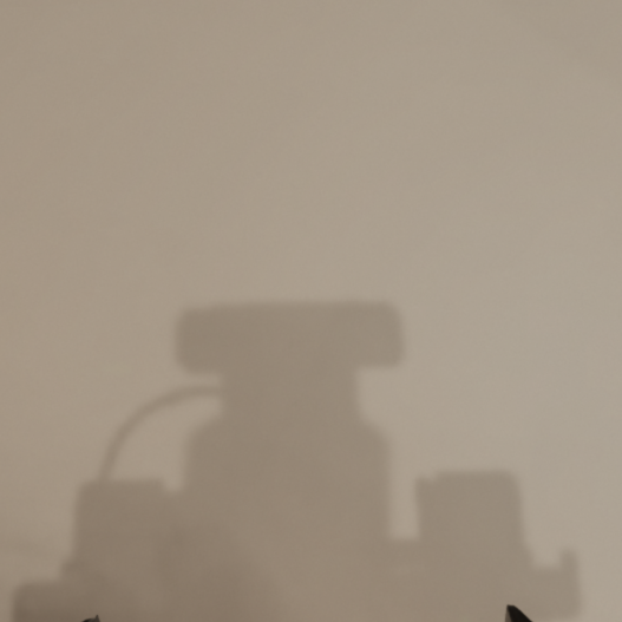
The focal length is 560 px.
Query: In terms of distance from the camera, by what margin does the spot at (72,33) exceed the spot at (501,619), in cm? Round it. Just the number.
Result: 10
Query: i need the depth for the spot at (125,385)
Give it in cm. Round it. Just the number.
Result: 21
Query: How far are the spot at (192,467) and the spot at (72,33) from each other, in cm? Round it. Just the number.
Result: 21
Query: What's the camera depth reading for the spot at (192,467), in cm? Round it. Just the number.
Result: 20
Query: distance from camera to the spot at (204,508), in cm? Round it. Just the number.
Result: 19
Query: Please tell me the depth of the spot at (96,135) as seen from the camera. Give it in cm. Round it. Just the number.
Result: 25
